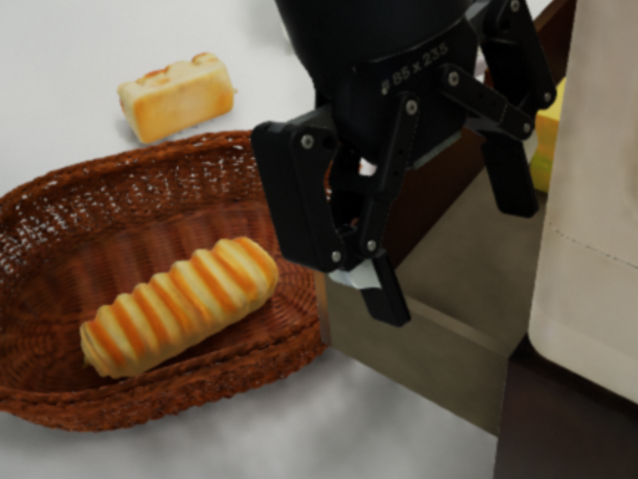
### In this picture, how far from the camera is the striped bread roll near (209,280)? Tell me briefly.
662 mm.

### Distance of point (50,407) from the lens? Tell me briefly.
Estimated at 570 mm.

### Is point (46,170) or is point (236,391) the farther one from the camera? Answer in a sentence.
Point (46,170) is the farther one.

